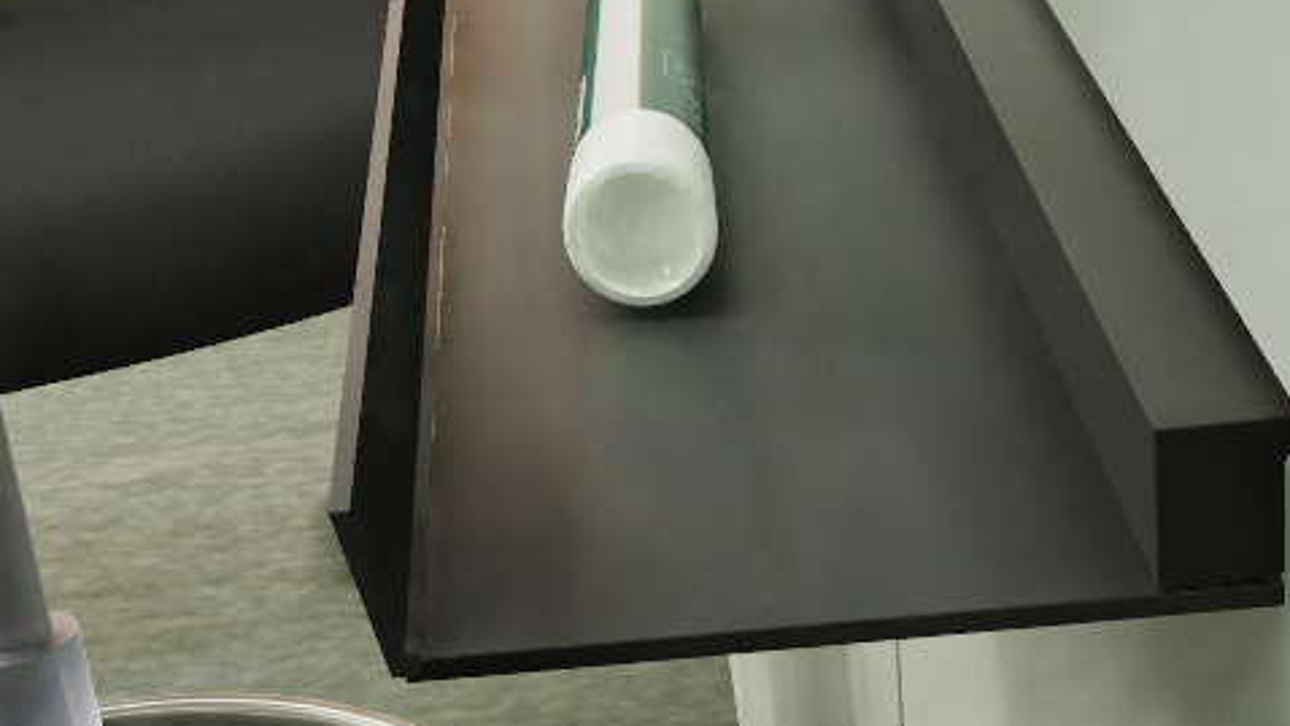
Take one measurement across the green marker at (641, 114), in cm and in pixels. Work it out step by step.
Actual size ≈ 1.5 cm
Opposite edges: (577, 114), (706, 114)
Size in pixels = 706 − 577 = 129 px
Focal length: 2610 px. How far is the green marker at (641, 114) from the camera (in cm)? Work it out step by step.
Distance from the camera = focal length × actual size ÷ size in pixels = 2610 × 1.5 ÷ 129 = 30.3 cm
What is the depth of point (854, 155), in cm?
32.9
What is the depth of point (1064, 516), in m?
0.243
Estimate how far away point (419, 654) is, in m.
0.228
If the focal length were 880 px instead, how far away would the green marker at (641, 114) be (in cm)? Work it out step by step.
Distance from the camera = focal length × actual size ÷ size in pixels = 880 × 1.5 ÷ 129 = 10.2 cm
